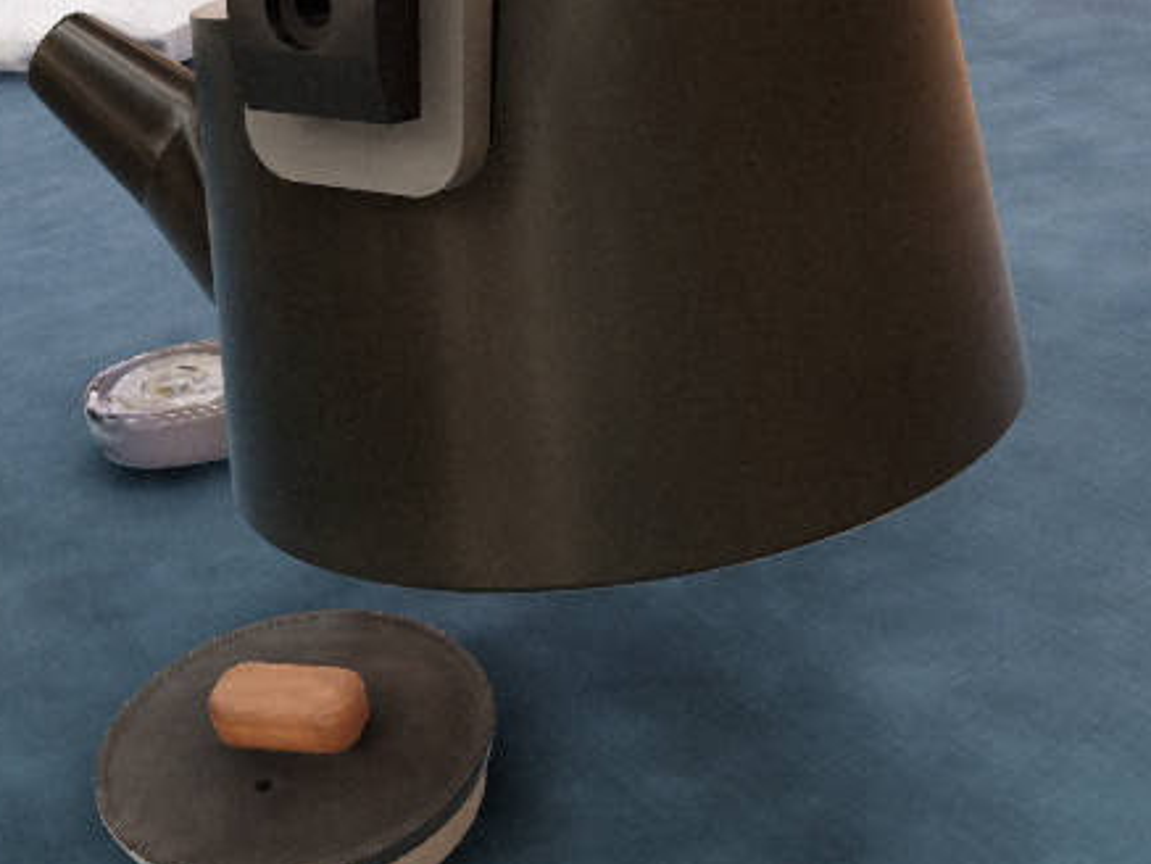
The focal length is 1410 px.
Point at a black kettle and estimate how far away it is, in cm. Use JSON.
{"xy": [478, 372], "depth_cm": 13.0}
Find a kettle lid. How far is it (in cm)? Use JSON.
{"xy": [238, 770], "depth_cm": 19.9}
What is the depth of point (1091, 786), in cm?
20.2
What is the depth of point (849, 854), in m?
0.196
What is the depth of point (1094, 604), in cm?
23.4
